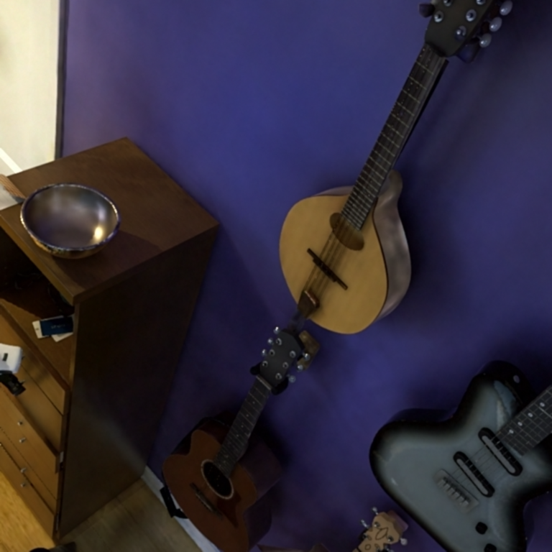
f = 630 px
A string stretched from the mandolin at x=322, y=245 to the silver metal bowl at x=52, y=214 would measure 0.61 metres.
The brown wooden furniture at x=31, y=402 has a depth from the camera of 1.78 metres.
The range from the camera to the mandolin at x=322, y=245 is 1.16 metres.
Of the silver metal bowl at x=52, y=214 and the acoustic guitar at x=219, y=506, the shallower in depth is the silver metal bowl.
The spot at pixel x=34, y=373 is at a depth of 1.64 metres.
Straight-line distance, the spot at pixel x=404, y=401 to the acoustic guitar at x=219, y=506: 0.73 metres.
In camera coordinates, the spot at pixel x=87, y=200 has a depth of 1.38 metres.
